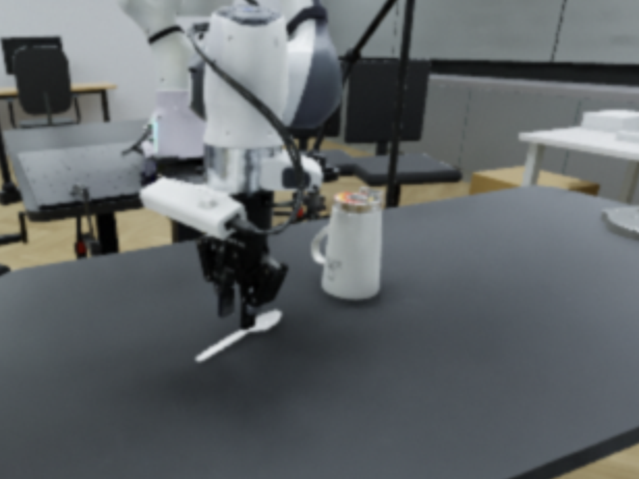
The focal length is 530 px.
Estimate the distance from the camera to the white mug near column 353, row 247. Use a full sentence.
In camera coordinates, the white mug near column 353, row 247 has a depth of 77.1 cm.

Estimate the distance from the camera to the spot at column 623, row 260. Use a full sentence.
In camera coordinates, the spot at column 623, row 260 has a depth of 99.5 cm.

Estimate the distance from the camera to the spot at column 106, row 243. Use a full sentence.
In camera coordinates, the spot at column 106, row 243 has a depth of 209.0 cm.

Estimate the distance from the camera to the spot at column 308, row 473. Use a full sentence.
In camera coordinates, the spot at column 308, row 473 has a depth of 46.1 cm.

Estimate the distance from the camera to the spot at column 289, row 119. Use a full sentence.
In camera coordinates, the spot at column 289, row 119 has a depth of 64.8 cm.

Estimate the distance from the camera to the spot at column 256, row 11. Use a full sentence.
In camera coordinates, the spot at column 256, row 11 has a depth of 53.0 cm.

